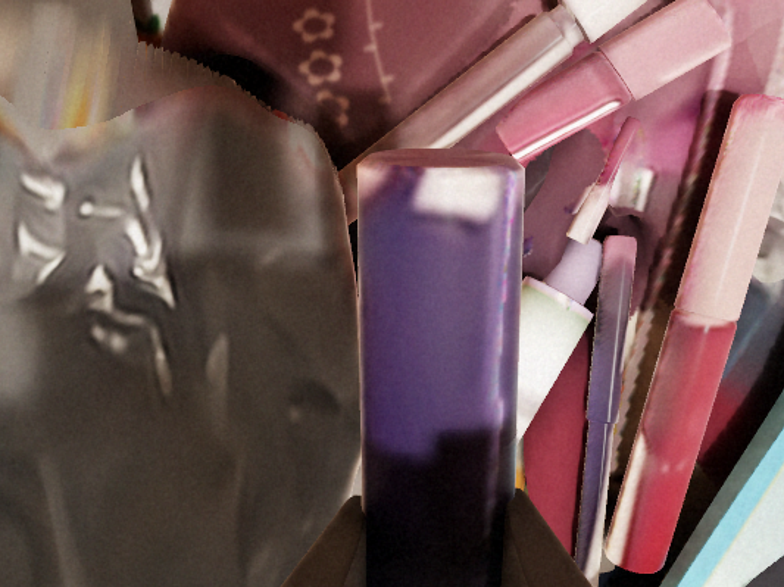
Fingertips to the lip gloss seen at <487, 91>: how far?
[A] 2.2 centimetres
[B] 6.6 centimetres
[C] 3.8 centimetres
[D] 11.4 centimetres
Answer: [D] 11.4 centimetres
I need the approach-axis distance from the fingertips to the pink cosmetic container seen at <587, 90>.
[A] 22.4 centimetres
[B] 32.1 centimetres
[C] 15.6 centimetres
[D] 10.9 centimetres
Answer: [D] 10.9 centimetres
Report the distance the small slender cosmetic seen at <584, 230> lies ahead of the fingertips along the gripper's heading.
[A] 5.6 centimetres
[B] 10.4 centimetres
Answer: [B] 10.4 centimetres
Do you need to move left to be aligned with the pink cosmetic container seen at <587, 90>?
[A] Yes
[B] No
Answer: [B] No
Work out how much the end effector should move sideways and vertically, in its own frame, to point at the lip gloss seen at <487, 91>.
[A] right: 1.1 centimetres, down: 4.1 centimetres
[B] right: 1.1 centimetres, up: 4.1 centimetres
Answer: [B] right: 1.1 centimetres, up: 4.1 centimetres
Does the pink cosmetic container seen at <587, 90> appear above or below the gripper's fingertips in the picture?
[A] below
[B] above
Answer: [B] above
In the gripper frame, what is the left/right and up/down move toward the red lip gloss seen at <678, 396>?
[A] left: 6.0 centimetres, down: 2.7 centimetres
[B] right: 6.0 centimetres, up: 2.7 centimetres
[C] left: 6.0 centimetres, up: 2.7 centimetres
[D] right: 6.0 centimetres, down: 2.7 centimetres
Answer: [D] right: 6.0 centimetres, down: 2.7 centimetres
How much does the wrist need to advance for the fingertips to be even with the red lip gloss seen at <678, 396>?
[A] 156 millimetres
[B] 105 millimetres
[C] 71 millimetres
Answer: [C] 71 millimetres
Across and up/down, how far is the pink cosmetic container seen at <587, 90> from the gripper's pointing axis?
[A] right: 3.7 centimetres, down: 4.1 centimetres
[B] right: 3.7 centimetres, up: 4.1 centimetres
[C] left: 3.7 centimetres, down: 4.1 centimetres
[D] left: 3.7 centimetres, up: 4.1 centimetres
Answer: [B] right: 3.7 centimetres, up: 4.1 centimetres
